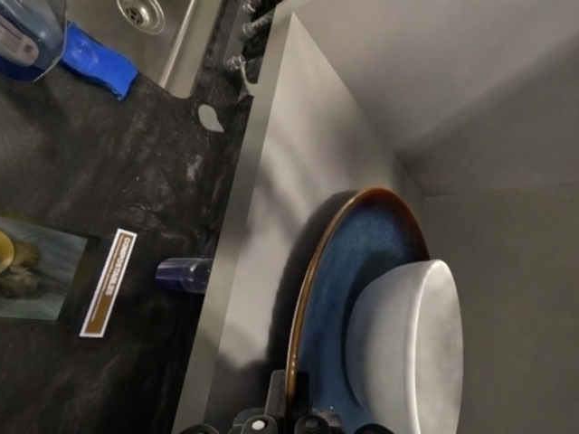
Work out how far the blue sponge seen at 84,51 is from the white bowl seen at 390,369. Answer in millimetres. Reply in plain English. Somewhere around 640 millimeters.
The blue sponge seen at 84,51 vs the faucet handle seen at 246,86, which is nearer the lens? Reply in plain English. The blue sponge is in front.
Between pixel 343,383 and the faucet handle seen at 246,86, what's the distance, in millimetres? Reply in plain English. They're about 709 millimeters apart.
Give an estimate of the distance between pixel 425,297 and pixel 136,387. Answer in millimetres. Reply in plain English. Somewhere around 562 millimeters.
Is distance camera to pixel 27,201 smaller than 190 millimeters? no
